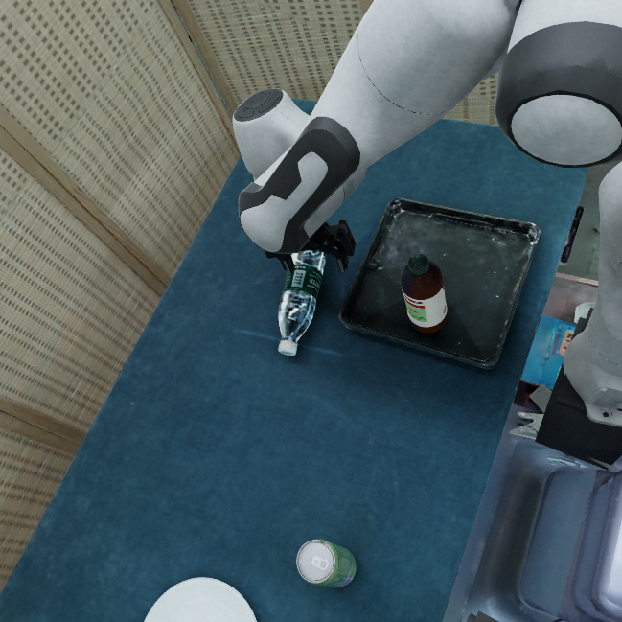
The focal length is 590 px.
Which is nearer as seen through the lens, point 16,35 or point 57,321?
point 16,35

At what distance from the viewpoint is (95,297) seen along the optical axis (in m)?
1.486

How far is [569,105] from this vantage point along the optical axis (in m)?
0.352

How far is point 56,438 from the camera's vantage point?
148.8 cm

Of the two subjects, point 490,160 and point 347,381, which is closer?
point 347,381

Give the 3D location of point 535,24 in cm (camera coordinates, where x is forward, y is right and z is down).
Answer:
(36.8, 13.9, -17.8)

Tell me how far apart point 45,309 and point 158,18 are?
2.389 ft

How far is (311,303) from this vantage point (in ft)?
3.465

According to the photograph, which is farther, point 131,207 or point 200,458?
point 131,207

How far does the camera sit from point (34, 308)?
1327 mm

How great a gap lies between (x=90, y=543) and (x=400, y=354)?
0.636 metres

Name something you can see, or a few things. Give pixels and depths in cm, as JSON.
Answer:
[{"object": "green can", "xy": [341, 570], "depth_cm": 79.3}, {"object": "black tray", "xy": [497, 271], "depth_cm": 104.1}, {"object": "dark brown bottle", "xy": [425, 319], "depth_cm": 97.4}]

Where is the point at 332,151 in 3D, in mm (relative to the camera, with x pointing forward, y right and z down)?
(540, 19, -146)

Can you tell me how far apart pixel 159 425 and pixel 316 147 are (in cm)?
70.7

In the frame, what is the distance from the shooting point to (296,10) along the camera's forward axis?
1.302 meters

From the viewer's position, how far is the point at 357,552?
2.950ft

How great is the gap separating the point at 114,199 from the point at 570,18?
1.280 metres

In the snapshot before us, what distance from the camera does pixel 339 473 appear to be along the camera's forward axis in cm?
95.8
